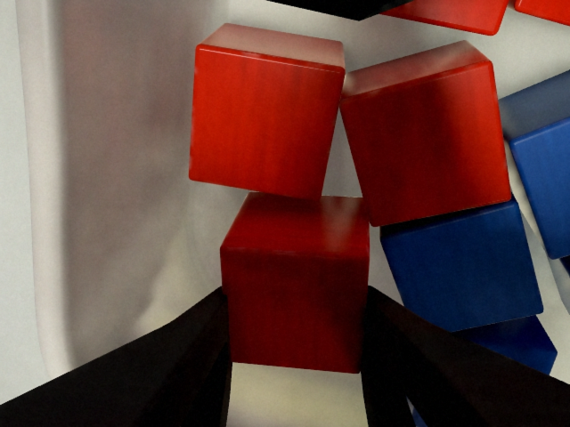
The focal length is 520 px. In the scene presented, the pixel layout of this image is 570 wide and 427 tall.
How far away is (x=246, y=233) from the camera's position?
11.4cm

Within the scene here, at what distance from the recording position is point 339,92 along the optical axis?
10.9 centimetres

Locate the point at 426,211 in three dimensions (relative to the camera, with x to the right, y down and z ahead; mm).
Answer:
(32, -1, 117)

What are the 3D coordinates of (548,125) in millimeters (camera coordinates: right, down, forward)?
(54, -18, 106)

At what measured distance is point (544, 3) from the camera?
10.9 centimetres

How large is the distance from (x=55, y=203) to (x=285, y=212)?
0.051 m

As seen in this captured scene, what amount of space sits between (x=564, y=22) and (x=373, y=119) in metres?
0.046

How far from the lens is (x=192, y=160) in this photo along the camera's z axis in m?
0.118

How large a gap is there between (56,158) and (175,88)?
4.3 centimetres

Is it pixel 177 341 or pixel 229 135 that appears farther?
pixel 229 135

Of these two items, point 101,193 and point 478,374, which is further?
point 101,193

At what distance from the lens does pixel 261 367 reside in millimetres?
163

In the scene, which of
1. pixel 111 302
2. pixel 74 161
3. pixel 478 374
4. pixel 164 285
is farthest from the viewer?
pixel 164 285

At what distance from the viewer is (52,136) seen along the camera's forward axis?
0.089 metres

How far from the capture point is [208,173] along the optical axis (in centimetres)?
12.0

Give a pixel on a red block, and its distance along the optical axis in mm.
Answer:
(411, 109), 108 mm

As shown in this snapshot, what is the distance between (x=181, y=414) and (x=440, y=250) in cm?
7.3

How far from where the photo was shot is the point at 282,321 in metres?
0.114
